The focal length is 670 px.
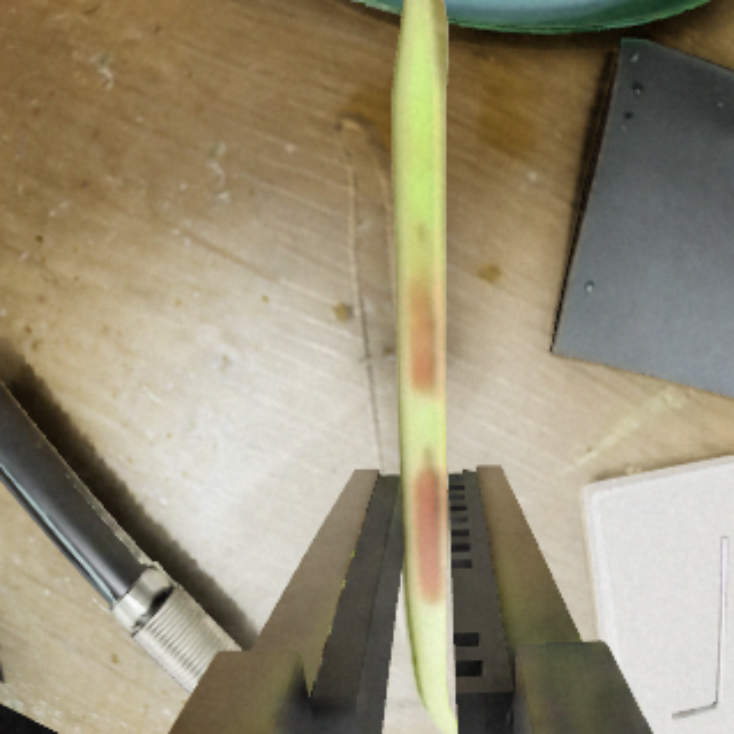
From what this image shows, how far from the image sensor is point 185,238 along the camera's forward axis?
137 millimetres

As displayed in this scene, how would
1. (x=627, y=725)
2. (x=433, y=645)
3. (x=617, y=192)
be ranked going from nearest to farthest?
1. (x=627, y=725)
2. (x=433, y=645)
3. (x=617, y=192)

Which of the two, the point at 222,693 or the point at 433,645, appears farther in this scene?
the point at 433,645

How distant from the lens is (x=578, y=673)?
0.033 m

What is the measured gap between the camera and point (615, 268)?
13.0 cm

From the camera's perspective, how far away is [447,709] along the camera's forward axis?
0.093 meters

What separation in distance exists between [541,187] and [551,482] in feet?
0.206

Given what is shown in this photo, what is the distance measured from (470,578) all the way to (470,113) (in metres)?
0.105

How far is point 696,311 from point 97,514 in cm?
13.0

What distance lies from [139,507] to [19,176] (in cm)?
8.0

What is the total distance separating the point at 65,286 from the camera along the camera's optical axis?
13.8 cm

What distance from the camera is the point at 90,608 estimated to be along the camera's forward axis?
14.5 cm

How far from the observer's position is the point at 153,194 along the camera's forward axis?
136 mm

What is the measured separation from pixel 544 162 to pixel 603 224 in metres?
0.018

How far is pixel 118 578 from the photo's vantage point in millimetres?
126

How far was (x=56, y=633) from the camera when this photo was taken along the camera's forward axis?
14.7 cm

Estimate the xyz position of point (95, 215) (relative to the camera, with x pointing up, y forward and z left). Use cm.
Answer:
(3.5, 13.7, 5.8)

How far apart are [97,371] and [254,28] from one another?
78 millimetres

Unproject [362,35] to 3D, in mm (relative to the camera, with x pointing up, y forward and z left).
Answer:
(70, 131, 4)

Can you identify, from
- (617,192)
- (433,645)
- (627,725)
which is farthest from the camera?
(617,192)

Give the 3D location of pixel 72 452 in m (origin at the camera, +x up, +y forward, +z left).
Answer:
(-0.015, 0.142, 0.066)

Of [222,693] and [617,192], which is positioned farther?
[617,192]
